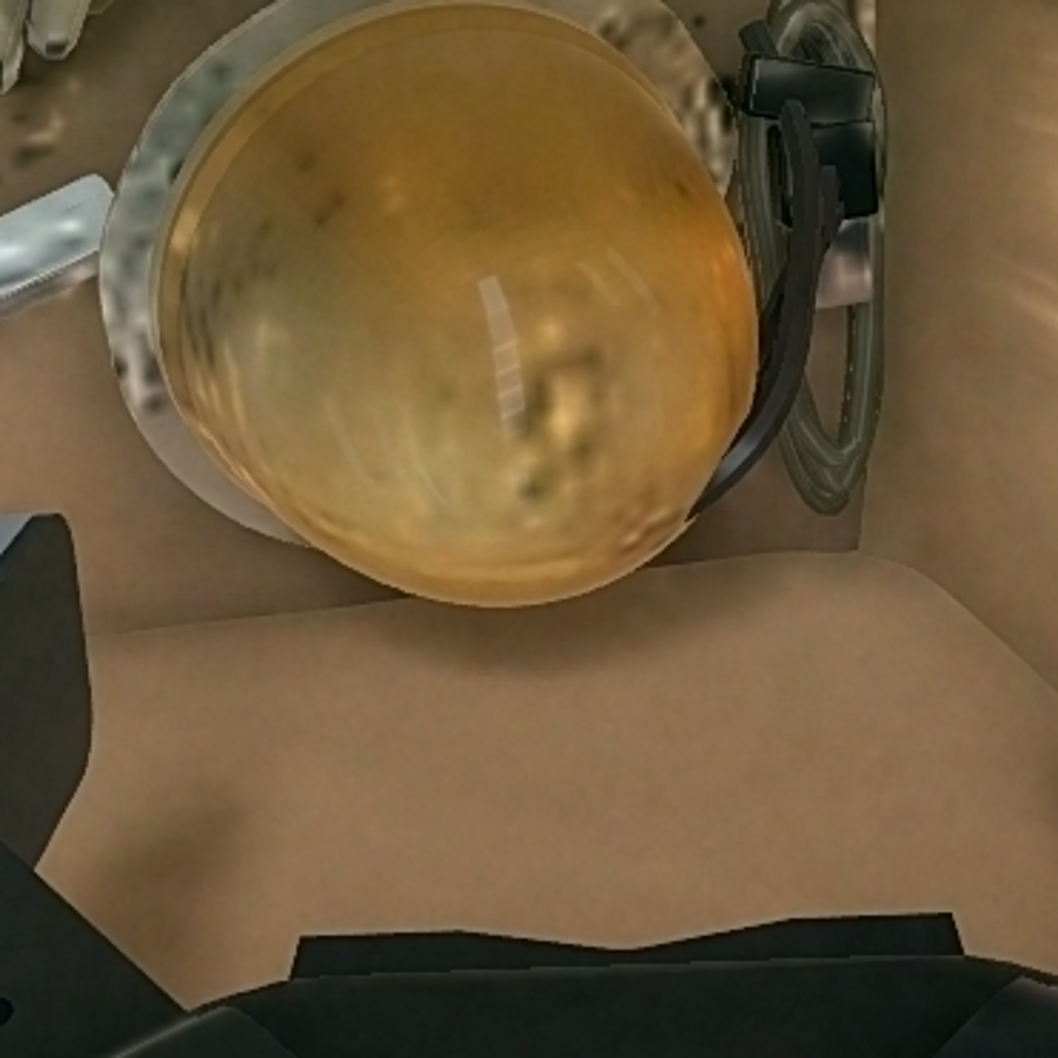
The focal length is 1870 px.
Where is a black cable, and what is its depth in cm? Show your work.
Position in the image: (819, 55)
Edge pixels: (784, 458), (834, 3)
Size in the image = sqrt((834 - 784)**2 + (458 - 3)**2) = 458 px
Physical size ~ 6.7 cm
Depth = focal length * physical size / size in the image = 1870 * 6.7 / 458 = 27.4 cm
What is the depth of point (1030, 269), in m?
0.226
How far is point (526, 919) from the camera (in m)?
0.183
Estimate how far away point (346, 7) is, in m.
0.228
